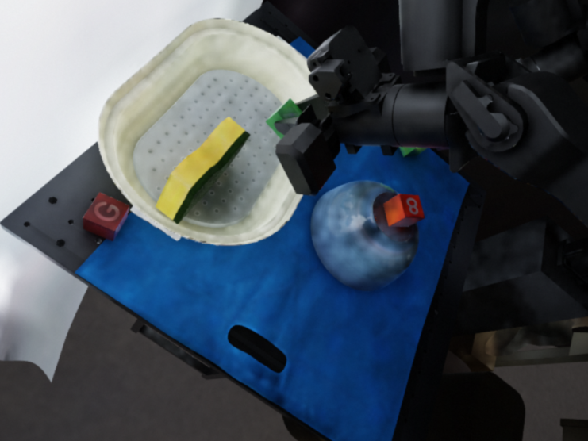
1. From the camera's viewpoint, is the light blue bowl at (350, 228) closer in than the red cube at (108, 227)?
No.
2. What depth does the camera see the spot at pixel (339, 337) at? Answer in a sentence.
The spot at pixel (339, 337) sits 17.8 inches from the camera.
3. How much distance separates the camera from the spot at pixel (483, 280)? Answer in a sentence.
From the lens, the spot at pixel (483, 280) is about 31.1 inches away.
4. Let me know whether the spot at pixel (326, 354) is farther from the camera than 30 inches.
No.
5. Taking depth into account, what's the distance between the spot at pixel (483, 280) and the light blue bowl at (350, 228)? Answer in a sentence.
Taking depth into account, the spot at pixel (483, 280) and the light blue bowl at (350, 228) are 19.0 inches apart.
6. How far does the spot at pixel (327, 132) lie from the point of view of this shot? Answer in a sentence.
The depth of the spot at pixel (327, 132) is 15.2 inches.
